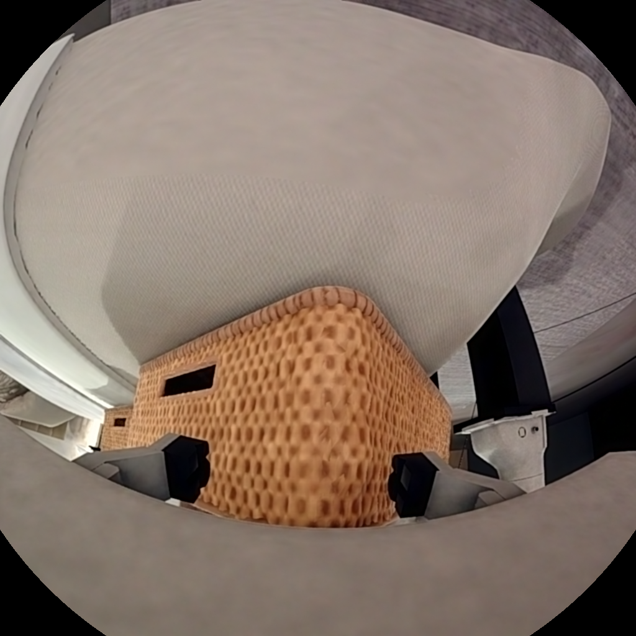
Tell me if the spot at pixel x=153, y=89 is beyond 5 centimeters from the camera.
Yes

Tell me if the spot at pixel x=335, y=101 is beyond 5 centimeters from the camera.
Yes

Tell me if the spot at pixel x=91, y=144 is beyond 6 centimeters from the camera.
Yes

Tell me if the spot at pixel x=471, y=171 is beyond 30 centimeters from the camera.
No

Tell me if the spot at pixel x=248, y=87 is beyond 30 centimeters from the camera.
No

